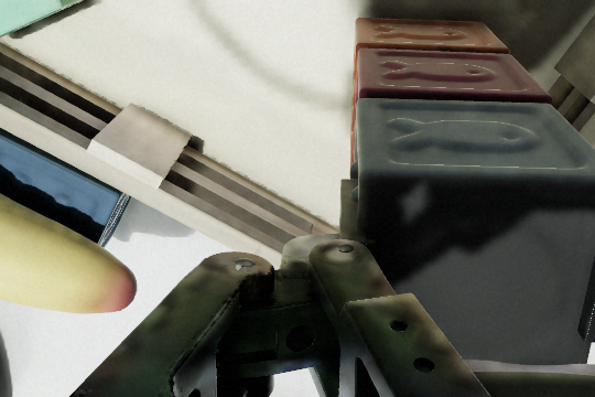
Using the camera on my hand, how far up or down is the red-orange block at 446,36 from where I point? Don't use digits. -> up twenty-eight millimetres
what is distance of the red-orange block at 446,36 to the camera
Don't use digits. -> two hundred forty-four millimetres
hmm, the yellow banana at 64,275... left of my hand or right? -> left
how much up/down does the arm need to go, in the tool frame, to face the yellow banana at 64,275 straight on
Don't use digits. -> down forty-nine millimetres
